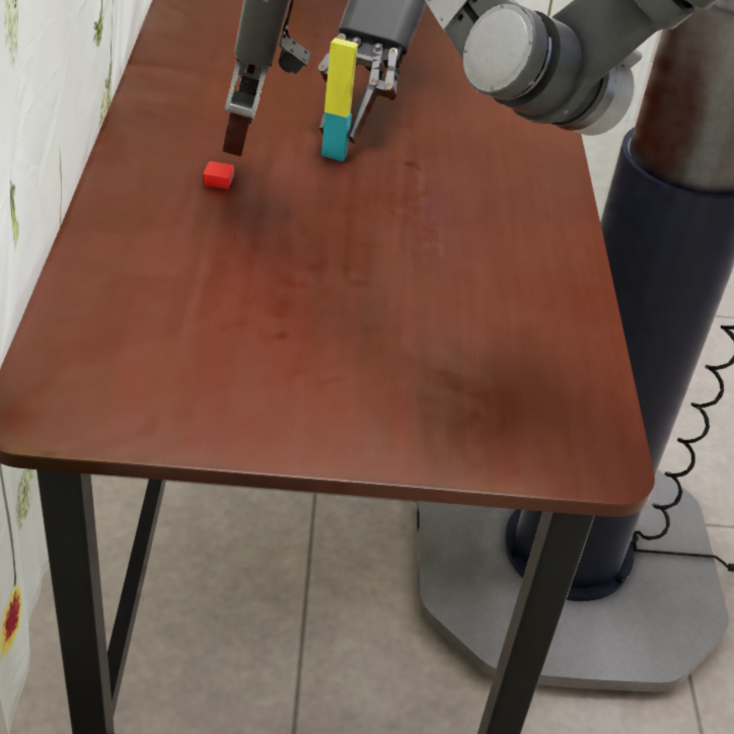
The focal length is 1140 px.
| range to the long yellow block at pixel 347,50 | 1.28 metres. |
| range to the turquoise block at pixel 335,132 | 1.35 metres. |
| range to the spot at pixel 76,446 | 0.99 metres. |
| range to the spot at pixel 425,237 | 1.27 metres. |
